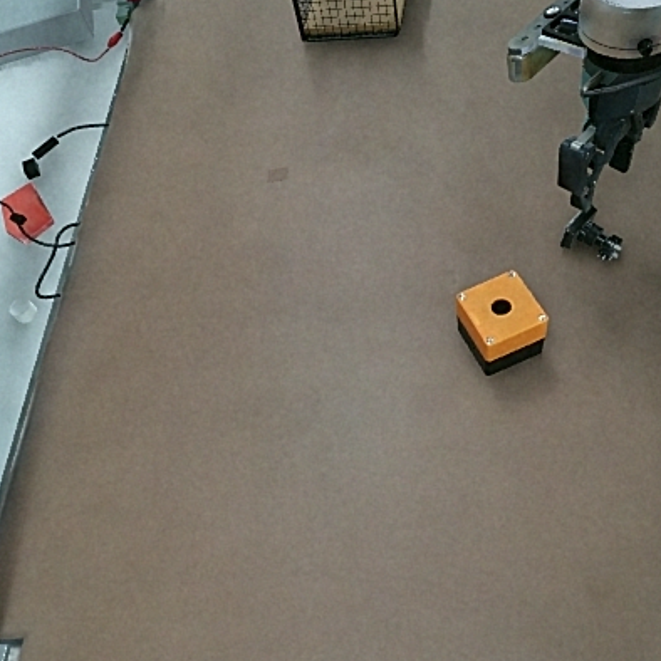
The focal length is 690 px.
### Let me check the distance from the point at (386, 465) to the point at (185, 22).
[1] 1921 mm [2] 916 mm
[2] 916 mm

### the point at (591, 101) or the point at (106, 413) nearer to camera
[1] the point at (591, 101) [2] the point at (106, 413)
[1] the point at (591, 101)

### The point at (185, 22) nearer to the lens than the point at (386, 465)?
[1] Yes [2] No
[2] No

